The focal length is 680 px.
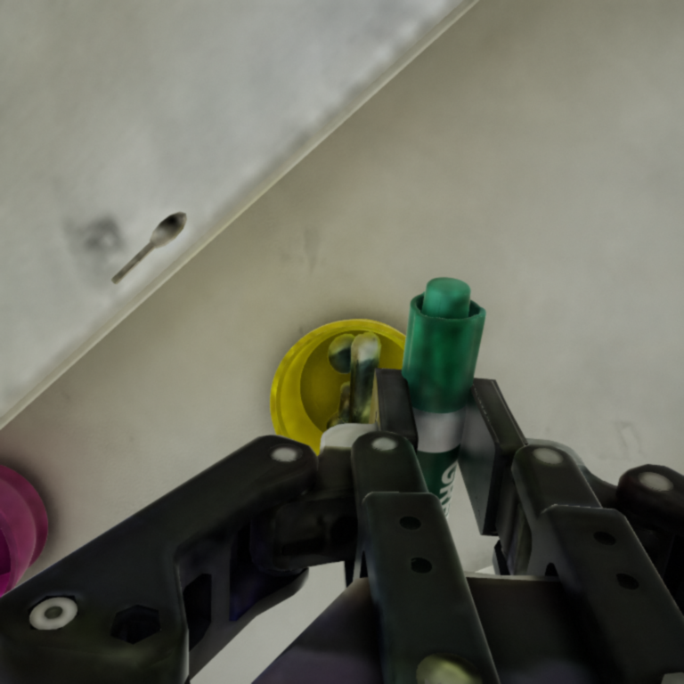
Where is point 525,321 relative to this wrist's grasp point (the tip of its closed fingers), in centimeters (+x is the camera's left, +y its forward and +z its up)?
(-5.0, 8.9, 2.6)

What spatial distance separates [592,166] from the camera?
25.0 cm

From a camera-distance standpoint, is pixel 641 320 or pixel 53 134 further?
pixel 641 320

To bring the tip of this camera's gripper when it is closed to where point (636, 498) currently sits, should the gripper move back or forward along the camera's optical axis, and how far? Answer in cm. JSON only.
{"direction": "back", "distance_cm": 5.4}

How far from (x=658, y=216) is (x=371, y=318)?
11.3cm

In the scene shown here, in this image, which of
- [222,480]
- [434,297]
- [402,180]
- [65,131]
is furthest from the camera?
[402,180]

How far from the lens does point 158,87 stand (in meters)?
0.184

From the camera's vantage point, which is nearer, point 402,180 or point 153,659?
point 153,659

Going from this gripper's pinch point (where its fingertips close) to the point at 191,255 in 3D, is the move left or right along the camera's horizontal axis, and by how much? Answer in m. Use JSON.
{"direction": "left", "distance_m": 0.065}

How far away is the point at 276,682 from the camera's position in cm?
7.7

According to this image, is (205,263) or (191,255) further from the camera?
(205,263)

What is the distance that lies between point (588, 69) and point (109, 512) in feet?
0.847

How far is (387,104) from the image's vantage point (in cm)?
25.2

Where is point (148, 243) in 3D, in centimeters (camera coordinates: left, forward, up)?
(5.4, 18.7, 2.7)

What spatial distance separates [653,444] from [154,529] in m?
0.226

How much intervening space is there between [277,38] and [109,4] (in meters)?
0.046

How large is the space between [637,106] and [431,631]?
22.7 centimetres

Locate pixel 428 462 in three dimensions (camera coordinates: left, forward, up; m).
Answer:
(-0.021, 0.164, -0.029)

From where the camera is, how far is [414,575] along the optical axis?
8.6 centimetres

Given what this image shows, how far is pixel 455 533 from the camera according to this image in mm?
278

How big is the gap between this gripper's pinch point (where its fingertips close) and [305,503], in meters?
0.062

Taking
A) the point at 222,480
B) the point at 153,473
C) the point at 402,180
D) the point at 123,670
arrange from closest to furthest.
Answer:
the point at 123,670
the point at 222,480
the point at 402,180
the point at 153,473

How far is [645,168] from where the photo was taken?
0.248m

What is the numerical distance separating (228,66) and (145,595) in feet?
0.471

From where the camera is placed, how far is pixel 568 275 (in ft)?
0.843

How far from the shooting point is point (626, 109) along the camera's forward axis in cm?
24.6

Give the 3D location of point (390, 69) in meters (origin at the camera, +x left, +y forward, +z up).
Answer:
(-0.013, 0.180, 0.073)
